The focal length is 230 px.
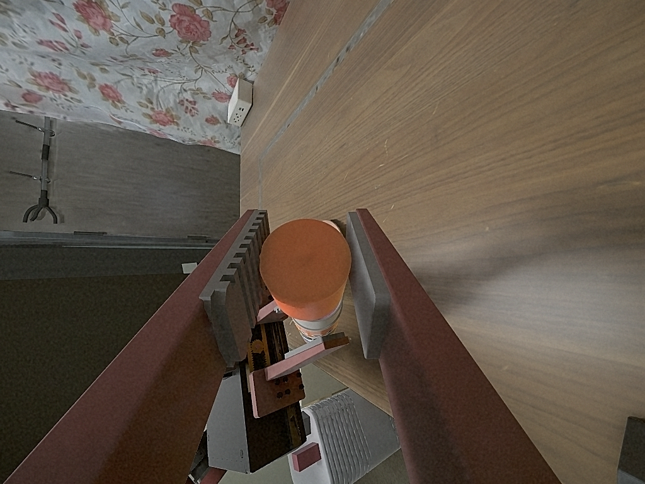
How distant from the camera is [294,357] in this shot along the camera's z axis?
0.136m

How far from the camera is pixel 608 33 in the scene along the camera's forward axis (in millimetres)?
127

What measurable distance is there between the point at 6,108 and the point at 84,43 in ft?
1.390

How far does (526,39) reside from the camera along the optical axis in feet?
0.514

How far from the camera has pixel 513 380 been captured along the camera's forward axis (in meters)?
0.157

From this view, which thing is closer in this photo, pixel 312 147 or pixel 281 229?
pixel 281 229

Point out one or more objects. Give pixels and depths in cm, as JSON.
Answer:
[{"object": "orange cap", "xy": [295, 258], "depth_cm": 6.4}, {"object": "white power strip", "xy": [236, 114], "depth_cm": 74.5}]

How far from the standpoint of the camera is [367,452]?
86.8 cm

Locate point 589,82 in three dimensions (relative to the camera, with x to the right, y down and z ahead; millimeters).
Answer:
(156, -93, 132)

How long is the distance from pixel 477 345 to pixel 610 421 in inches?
2.61

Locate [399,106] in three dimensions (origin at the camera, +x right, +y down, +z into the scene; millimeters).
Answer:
(83, -147, 244)

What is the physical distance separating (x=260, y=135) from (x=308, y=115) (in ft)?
0.925

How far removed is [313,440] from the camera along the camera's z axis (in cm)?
85.6

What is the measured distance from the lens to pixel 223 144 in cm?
90.5

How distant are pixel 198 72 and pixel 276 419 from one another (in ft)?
2.832

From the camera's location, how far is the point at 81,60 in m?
0.587

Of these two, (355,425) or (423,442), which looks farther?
(355,425)

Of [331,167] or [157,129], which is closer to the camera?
[331,167]
